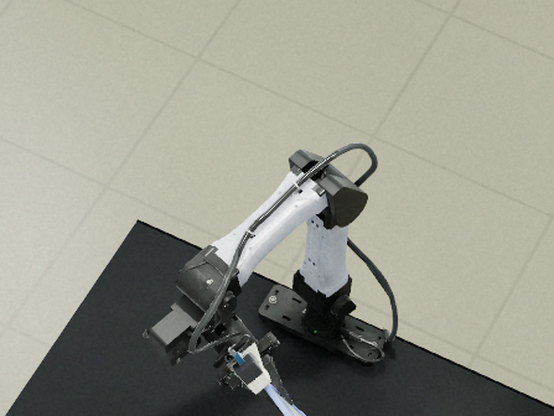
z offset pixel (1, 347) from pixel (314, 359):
0.86 m.
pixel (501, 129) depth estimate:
5.71 m.
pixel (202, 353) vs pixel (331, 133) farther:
Pixel (331, 133).
